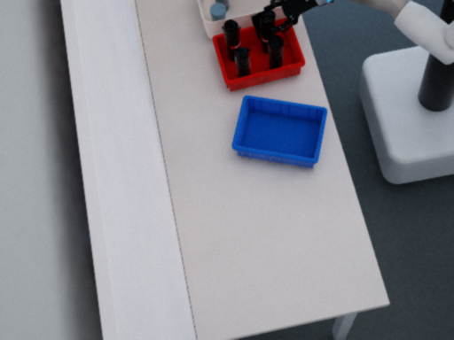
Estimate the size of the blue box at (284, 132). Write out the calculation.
True span ≈ 24.4 cm
Opposite edges: (236, 124), (322, 139)
Apparent span = sqrt((322 - 236)^2 + (139 - 124)^2) = 87 px
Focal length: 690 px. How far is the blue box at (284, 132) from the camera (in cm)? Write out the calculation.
Distance = focal length * true span / apparent span = 690 * 24.4 / 87 = 193.5 cm
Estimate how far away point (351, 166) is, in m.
2.742
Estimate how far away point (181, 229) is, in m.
1.899
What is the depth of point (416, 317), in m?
2.484
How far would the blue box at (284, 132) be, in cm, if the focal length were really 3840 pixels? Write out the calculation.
Distance = focal length * true span / apparent span = 3840 * 24.4 / 87 = 1077.0 cm
